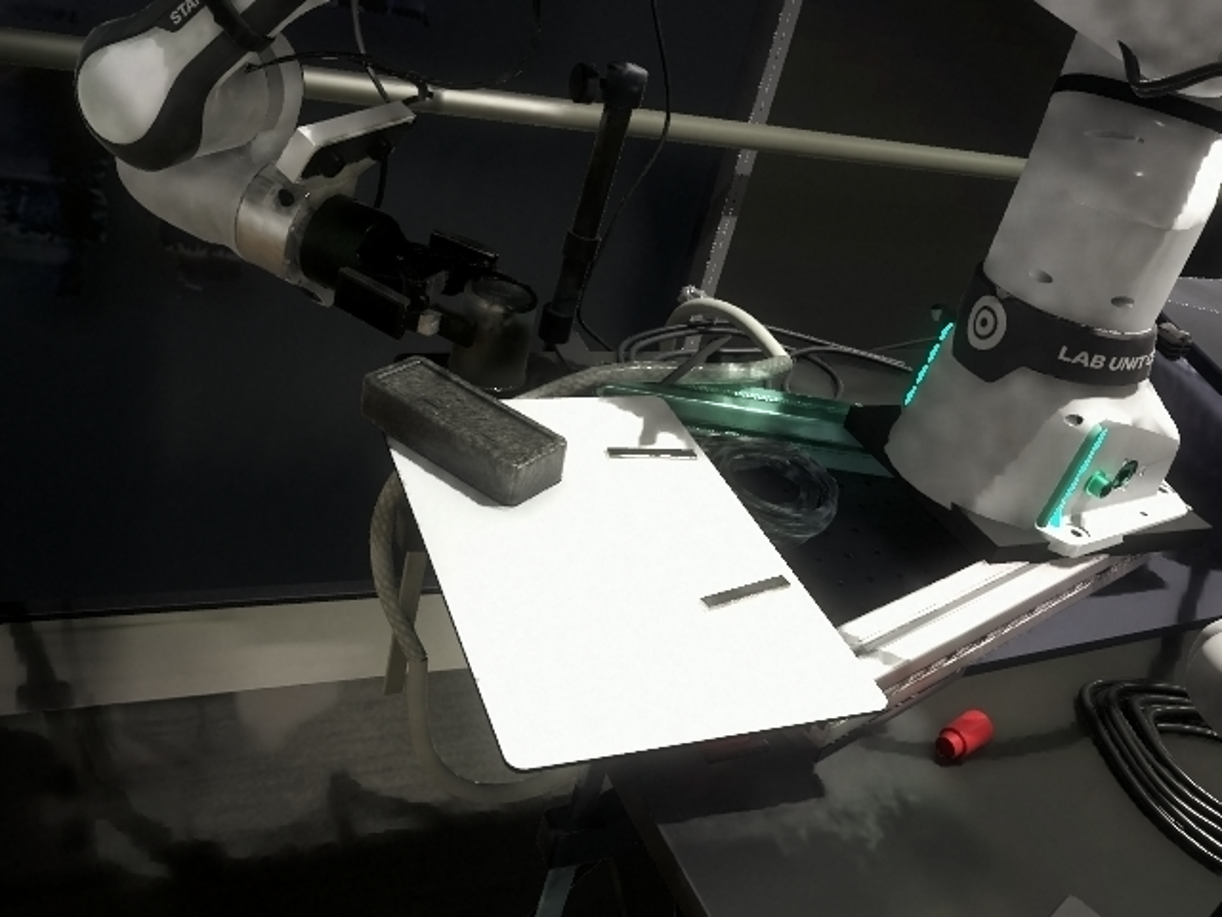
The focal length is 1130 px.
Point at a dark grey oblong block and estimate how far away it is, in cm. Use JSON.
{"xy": [464, 421], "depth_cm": 65.8}
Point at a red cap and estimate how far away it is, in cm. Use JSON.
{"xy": [961, 742], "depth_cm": 61.7}
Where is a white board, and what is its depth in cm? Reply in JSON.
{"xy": [615, 654], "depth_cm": 55.5}
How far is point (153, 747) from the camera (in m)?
1.614
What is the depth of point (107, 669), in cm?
171.5
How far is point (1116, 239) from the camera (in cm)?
65.0
